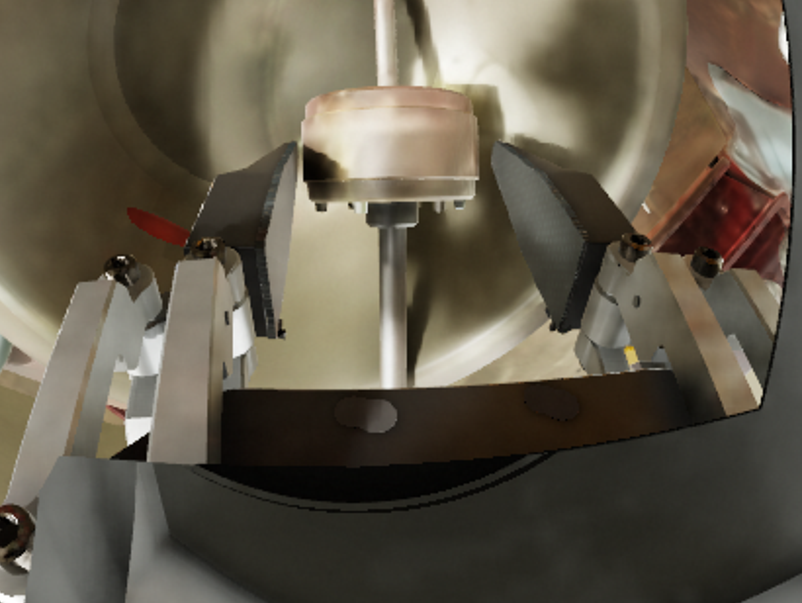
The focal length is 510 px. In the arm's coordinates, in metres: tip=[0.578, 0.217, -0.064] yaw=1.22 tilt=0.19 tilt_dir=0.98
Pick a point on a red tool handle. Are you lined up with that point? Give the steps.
Red tool handle: pixel (173, 230)
Going straight down, the gripper lands at: (391, 142)
Gap right in the image ≈ -0.067 m
Gap up in the image ≈ -0.032 m
Image right, in the arm's axes = (cos(yaw), sin(yaw)) = (cos(1.22), sin(1.22)) = (0.344, 0.939)
Image up, in the arm's axes = (-sin(yaw), cos(yaw)) = (-0.939, 0.344)
Move = gap right × image right + gap up × image up = -0.067 × (0.344, 0.939) + (-0.032) × (-0.939, 0.344) = (0.007, -0.074) m
Target = tip + move = (0.578, 0.217) + (0.007, -0.074) = (0.585, 0.143) m
Distance to move = √(0.007² + (-0.074)²) = 0.074 m
Lined up (within 0.02 m)? 0.074 ≥ 0.02, so no
